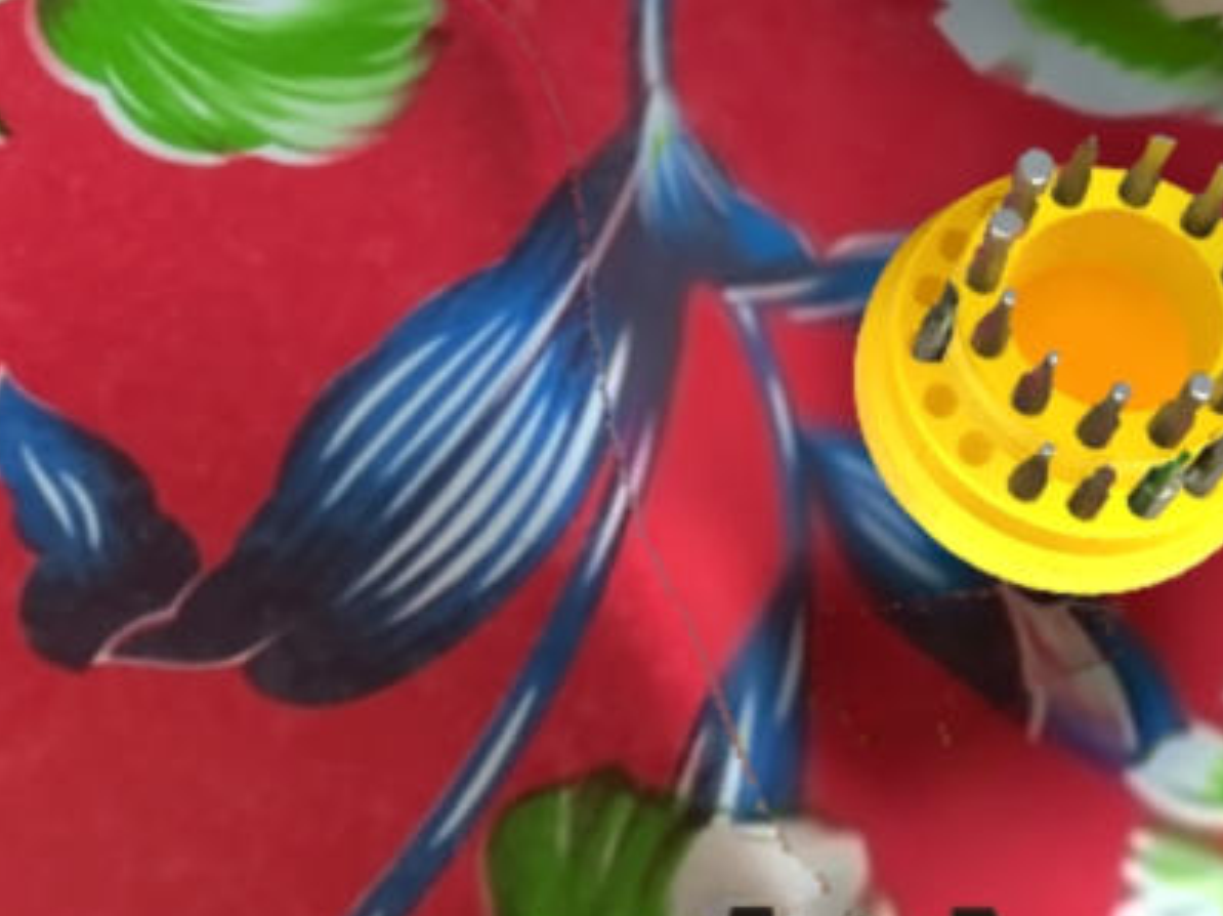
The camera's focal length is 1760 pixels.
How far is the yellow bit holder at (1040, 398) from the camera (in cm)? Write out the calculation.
True span ≈ 5.3 cm
Edge pixels: (1075, 148), (1075, 592)
Apparent span = 592 − 148 = 444 px
Depth = focal length × true span / apparent span = 1760 × 5.3 / 444 = 21.0 cm
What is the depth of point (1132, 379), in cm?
21.7
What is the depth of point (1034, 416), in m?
0.200
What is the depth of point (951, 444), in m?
0.209
